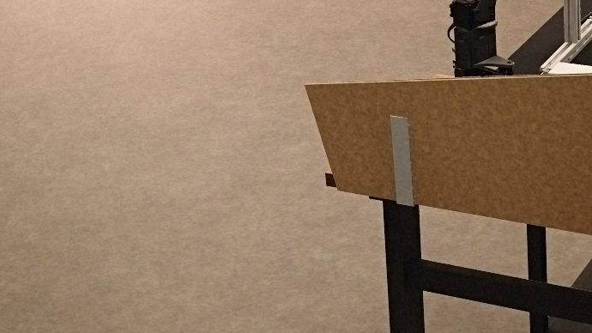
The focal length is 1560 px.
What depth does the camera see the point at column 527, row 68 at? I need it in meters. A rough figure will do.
2.4 m

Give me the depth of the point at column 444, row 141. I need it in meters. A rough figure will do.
1.9 m

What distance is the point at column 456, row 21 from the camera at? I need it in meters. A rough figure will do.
1.9 m

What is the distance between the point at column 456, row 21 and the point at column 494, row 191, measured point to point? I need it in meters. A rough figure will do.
0.2 m

